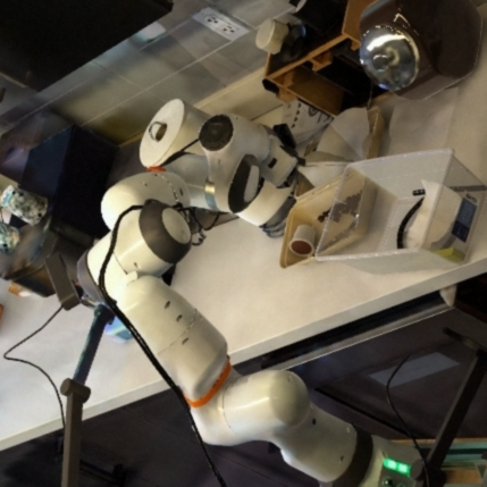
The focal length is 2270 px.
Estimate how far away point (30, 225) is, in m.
4.796
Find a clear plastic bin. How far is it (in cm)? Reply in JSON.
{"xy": [380, 178], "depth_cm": 420.3}
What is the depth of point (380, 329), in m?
4.205
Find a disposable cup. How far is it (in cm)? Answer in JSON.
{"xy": [33, 207], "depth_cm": 474.7}
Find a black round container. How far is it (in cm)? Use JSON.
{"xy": [293, 36], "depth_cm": 442.6}
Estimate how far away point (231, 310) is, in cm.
460.1
